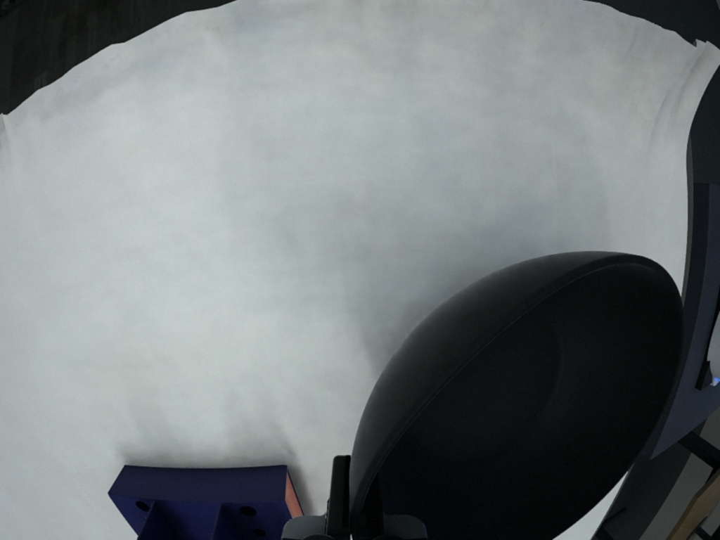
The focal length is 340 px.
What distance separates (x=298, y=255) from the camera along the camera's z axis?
15.9cm

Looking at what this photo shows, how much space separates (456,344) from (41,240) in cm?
22.2

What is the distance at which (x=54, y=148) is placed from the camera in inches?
4.93

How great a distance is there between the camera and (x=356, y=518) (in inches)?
3.20

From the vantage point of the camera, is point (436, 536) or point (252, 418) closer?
point (436, 536)

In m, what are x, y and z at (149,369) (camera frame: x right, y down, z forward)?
(-0.119, 0.056, 0.160)

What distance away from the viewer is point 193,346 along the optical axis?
0.528 ft

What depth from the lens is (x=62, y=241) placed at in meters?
0.139

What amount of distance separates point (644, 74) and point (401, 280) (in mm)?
212

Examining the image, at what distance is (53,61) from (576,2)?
153.9cm

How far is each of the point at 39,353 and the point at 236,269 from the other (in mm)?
162

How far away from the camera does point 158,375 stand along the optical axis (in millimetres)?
161

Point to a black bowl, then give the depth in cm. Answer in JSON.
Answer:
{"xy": [504, 432], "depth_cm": 17.2}

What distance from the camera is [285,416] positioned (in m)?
0.175

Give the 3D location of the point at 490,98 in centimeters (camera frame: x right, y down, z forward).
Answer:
(6.9, -9.1, 15.4)

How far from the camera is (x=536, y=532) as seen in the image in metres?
0.131

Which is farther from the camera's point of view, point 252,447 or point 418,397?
point 252,447

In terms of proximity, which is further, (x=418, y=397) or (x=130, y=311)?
(x=130, y=311)
